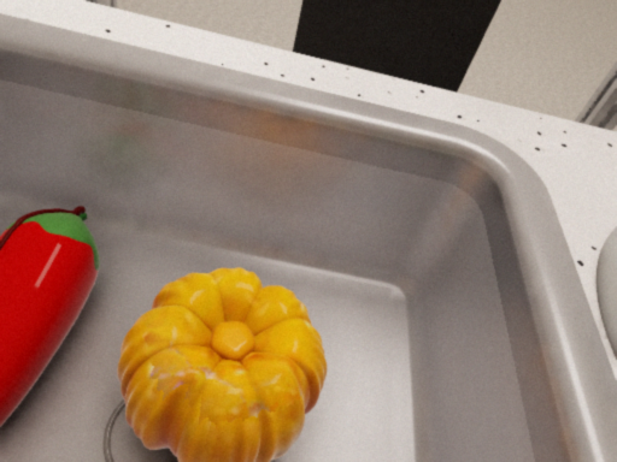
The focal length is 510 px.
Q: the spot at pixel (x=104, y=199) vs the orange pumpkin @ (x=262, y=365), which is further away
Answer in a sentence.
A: The spot at pixel (x=104, y=199) sits farther back.
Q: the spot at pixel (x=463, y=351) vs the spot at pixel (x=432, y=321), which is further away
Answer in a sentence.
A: The spot at pixel (x=432, y=321) sits farther back.
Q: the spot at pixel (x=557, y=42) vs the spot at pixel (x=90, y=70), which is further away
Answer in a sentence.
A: The spot at pixel (x=557, y=42) sits farther back.
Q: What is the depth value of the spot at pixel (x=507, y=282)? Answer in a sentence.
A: The depth is 14.5 cm.
